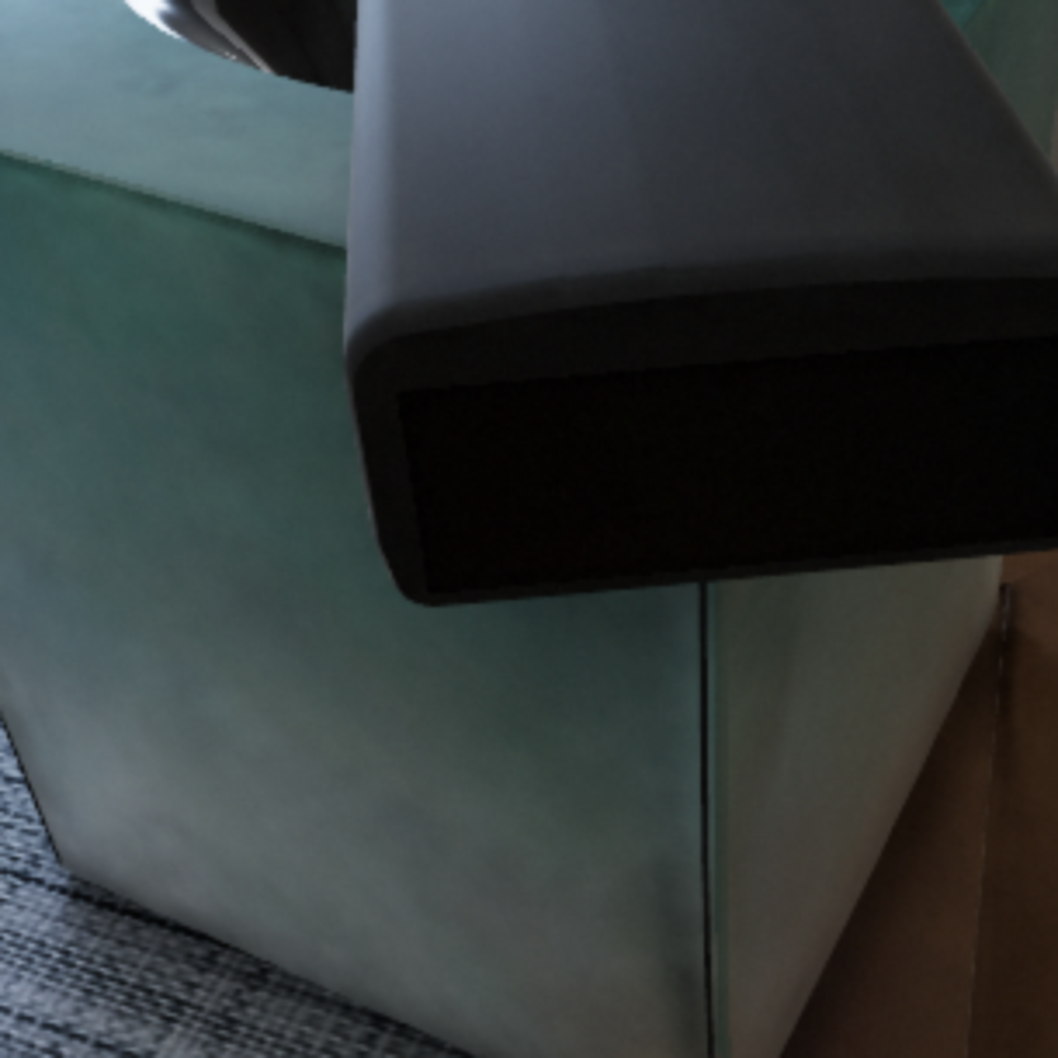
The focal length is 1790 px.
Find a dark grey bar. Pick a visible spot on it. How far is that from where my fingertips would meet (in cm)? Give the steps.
Where the fingertips would meet: at (647, 761), depth ≈ 8.8 cm
Dark grey bar: at (751, 102), depth ≈ 11.8 cm
Forward = object depth - fingertip depth = 11.8 - 8.8 = 3.0 cm
Right of the fingertips ≈ 0.7 cm
Down from the fingertips ≈ -3.9 cm
Total distance = sqrt(forward^2 + right^2 + down^2) = sqrt(3.0^2 + 0.7^2 + (-3.9)^2) = 5.0 cm
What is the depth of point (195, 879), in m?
0.245
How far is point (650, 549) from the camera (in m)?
0.113
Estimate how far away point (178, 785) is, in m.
0.230
